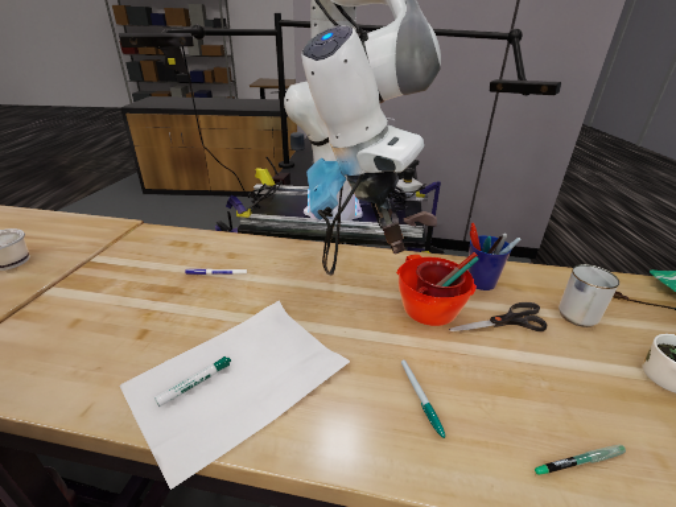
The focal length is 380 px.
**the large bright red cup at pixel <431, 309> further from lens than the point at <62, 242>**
No

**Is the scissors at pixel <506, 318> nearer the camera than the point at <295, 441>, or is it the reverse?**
The point at <295, 441>, I think.

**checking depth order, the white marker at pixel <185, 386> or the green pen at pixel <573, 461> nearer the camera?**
That's the green pen.

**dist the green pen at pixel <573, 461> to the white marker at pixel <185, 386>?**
I'd say 53.8 centimetres.

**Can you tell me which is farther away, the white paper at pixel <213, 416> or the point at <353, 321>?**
The point at <353, 321>, by depth.

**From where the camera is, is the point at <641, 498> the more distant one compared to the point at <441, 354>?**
No

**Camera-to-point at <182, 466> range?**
Around 47.4 centimetres.

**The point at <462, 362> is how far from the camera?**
About 63.1 centimetres from the camera.

